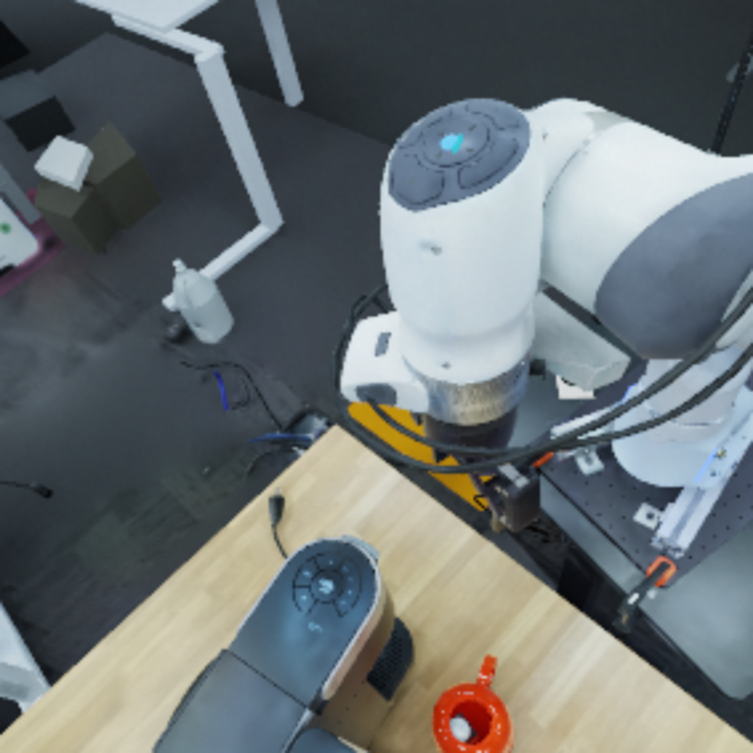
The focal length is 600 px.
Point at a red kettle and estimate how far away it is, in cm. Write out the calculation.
Position in the image: (490, 741)
Endpoints: (433, 731), (513, 722)
Size in the image = sqrt((513 - 433)^2 + (731 - 722)^2) = 81 px
Real size ≈ 10.1 cm
Depth = focal length * real size / size in the image = 600 * 10.1 / 81 = 74.8 cm
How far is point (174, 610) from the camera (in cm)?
100.0
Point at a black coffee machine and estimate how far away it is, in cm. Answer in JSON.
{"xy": [296, 682], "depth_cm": 59.7}
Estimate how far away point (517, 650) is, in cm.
86.5
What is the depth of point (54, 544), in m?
2.02
